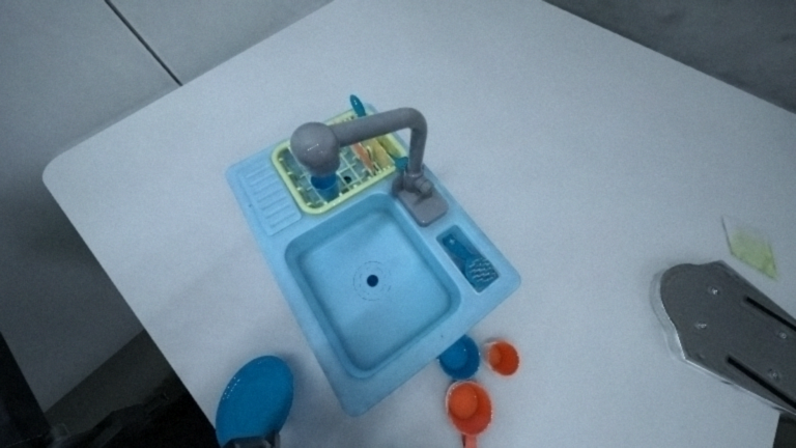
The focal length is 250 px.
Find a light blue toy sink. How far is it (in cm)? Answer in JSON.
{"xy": [408, 292], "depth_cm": 37.5}
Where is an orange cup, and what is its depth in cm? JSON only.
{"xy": [490, 355], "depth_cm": 37.6}
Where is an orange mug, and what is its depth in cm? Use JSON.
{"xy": [463, 394], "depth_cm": 35.6}
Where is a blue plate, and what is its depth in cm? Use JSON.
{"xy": [267, 396], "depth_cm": 30.8}
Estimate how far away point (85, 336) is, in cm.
81.0
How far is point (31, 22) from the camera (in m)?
0.396
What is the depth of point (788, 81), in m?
0.561
